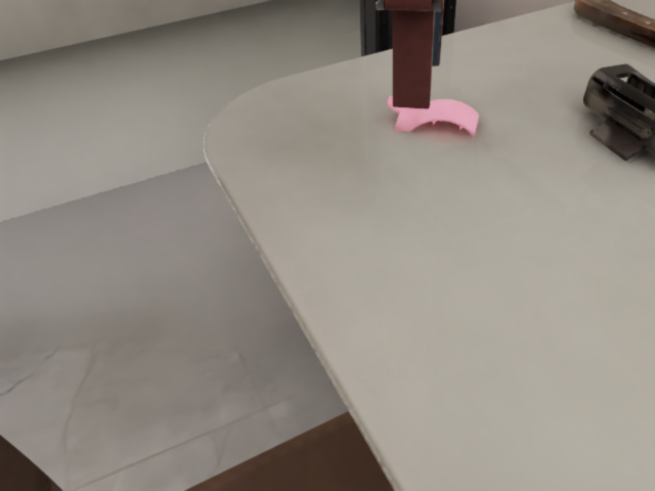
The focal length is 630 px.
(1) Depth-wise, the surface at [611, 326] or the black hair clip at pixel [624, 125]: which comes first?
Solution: surface at [611, 326]
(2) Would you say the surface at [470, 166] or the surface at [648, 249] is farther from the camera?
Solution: surface at [470, 166]
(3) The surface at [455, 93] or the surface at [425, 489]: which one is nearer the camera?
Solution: surface at [425, 489]
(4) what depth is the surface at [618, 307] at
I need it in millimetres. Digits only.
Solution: 316
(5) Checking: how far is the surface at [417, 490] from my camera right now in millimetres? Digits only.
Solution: 249
